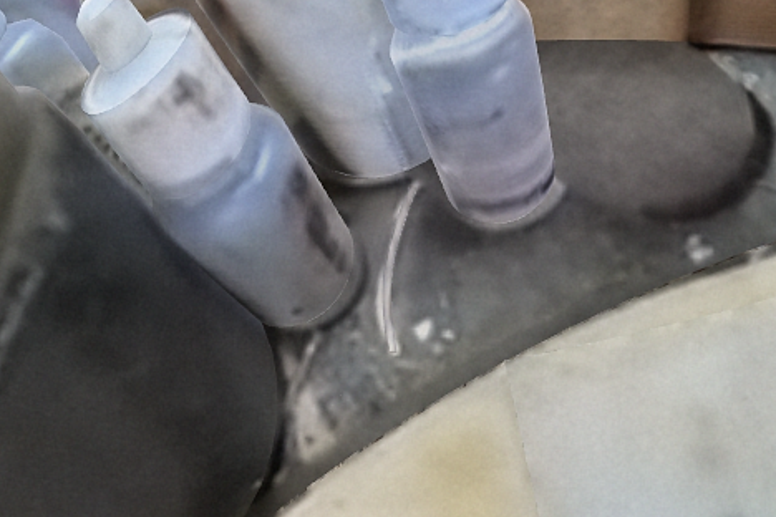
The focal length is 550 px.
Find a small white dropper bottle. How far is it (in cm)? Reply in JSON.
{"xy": [501, 98], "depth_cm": 7.8}
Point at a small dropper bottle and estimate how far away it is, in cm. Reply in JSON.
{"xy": [252, 222], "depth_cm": 7.6}
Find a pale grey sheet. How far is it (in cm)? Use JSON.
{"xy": [750, 451], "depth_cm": 6.5}
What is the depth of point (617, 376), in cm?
7.5
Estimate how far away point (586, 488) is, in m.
0.068
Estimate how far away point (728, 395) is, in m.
0.069
